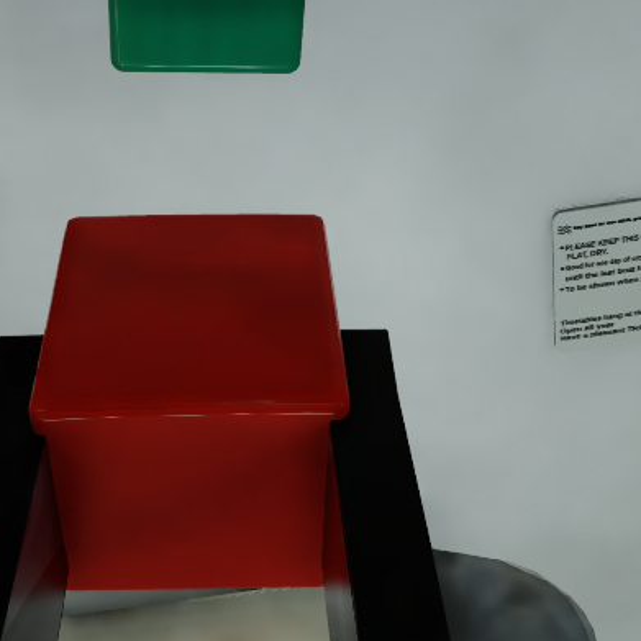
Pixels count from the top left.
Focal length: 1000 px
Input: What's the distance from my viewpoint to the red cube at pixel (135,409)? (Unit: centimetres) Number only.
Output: 9.1
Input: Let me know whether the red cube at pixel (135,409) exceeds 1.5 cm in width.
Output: yes
